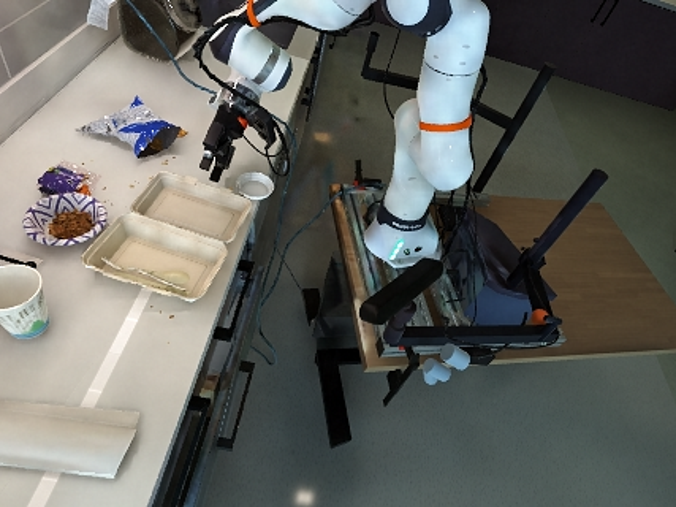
Which of these two is further from the camera: the drawer seen at (201,471), the patterned paper cup seen at (15,282)?
The drawer is further away.
Out of the beige takeaway container seen at (168,238) and the blue silver snack bag seen at (140,129), which is closer in?
the beige takeaway container
Please determine whether the folded paper towel seen at (67,431) is closer to the camera than the spot at pixel (584,366).
yep
How far is the patterned paper cup seen at (15,282) located from the drawer seen at (201,471)? Answer in metres.
I'd say 0.492 m.
Let me know whether the spot at pixel (399,154) is farther from the camera than 0.46 m.
yep
